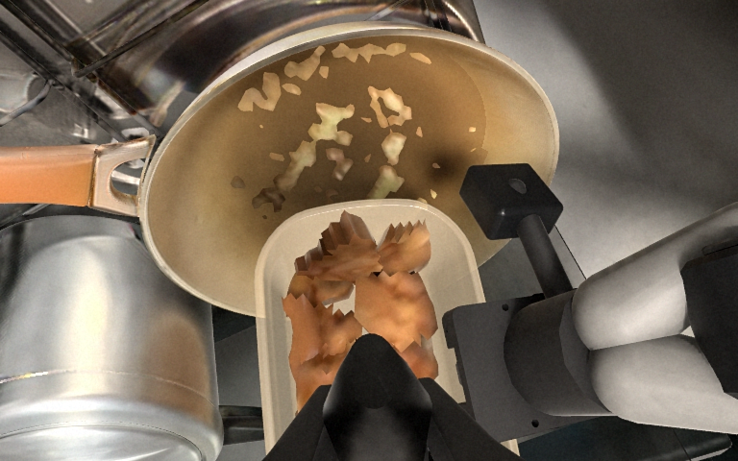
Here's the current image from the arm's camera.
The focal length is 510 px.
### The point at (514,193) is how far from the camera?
27.4 cm

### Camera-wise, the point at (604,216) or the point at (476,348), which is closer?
The point at (476,348)

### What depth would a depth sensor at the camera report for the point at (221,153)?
39.4 cm

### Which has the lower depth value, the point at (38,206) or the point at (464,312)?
The point at (464,312)

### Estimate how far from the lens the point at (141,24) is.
34.7 cm

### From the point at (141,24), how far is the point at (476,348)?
30.1 cm

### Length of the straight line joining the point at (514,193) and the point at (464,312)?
7.0 cm

